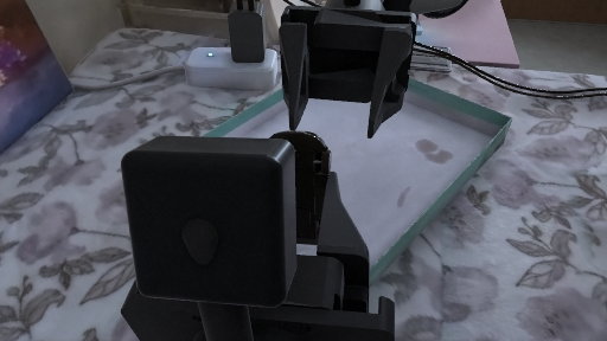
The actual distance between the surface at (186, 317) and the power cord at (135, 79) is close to 536 millimeters.
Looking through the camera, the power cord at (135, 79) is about 648 millimeters away.
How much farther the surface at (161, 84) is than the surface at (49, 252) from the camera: 214 millimeters.
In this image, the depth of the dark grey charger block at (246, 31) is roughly 602 millimeters.
